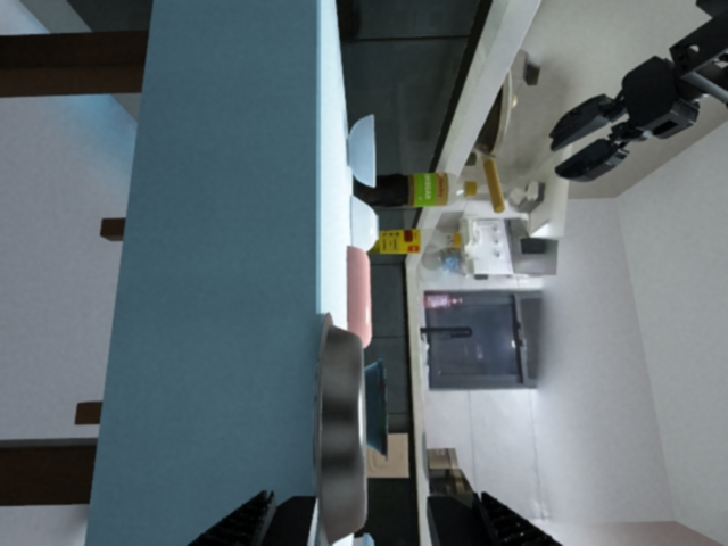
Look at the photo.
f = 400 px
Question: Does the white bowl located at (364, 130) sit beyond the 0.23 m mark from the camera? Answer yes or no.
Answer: Yes

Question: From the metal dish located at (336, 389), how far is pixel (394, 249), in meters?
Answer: About 0.582 m

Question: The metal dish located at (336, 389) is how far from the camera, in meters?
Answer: About 0.174 m

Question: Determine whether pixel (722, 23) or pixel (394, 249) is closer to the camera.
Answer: Pixel (722, 23)

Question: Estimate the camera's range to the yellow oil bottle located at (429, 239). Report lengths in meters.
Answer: About 0.736 m

